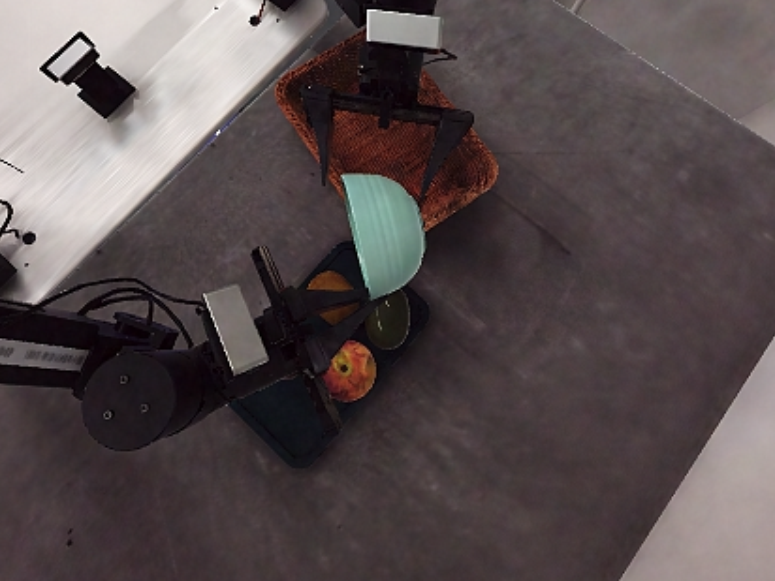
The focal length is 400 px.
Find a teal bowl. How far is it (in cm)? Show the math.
Pixel: (390, 245)
Opposite edges: (374, 175), (402, 287)
Span in the image = √((402 − 374)² + (287 − 175)²) = 115 px
Physical span ≈ 9.9 cm
Depth = focal length × physical span ÷ span in the image = 400 × 9.9 ÷ 115 = 34.4 cm
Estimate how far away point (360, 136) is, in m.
0.594
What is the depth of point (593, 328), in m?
0.537
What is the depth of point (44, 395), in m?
0.527
